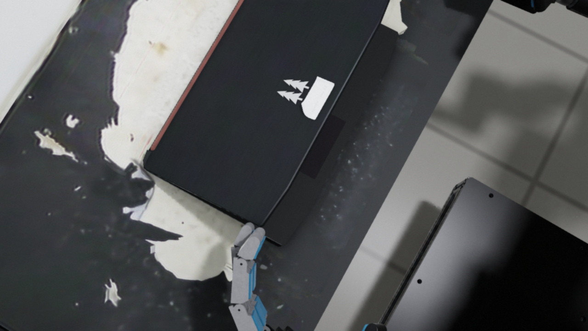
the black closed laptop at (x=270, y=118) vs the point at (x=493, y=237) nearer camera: the black closed laptop at (x=270, y=118)
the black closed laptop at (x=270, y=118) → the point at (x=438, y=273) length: 62.7 centimeters
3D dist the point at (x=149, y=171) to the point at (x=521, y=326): 84.7 centimeters
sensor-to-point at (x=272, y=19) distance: 97.1 centimeters
